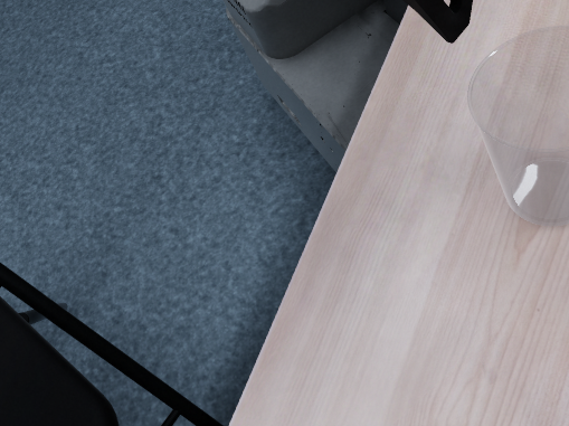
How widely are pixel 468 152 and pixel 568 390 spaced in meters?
0.15

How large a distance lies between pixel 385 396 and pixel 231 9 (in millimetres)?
854

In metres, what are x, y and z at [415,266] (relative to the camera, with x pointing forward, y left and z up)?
(0.376, -0.076, -0.031)

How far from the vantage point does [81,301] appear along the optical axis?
122.2 cm

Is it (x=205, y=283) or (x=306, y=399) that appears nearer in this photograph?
(x=306, y=399)

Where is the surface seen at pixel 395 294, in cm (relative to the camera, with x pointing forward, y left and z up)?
(37.1, -6.3, -4.7)

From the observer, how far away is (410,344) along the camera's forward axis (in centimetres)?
35.4

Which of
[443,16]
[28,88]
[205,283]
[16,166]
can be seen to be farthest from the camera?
[28,88]

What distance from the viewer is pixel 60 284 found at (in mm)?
1259

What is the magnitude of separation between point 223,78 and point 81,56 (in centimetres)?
46.2

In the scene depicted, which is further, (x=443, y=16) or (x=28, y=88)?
(x=28, y=88)

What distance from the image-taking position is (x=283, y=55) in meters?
1.01

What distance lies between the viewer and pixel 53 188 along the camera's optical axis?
1406 mm

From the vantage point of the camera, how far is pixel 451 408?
0.33 m

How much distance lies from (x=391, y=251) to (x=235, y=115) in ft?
3.26

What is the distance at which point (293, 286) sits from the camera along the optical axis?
39.4 cm

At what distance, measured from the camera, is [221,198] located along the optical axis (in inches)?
48.74

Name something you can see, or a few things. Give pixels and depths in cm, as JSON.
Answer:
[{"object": "clear cup", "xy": [546, 160], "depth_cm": 29.4}]
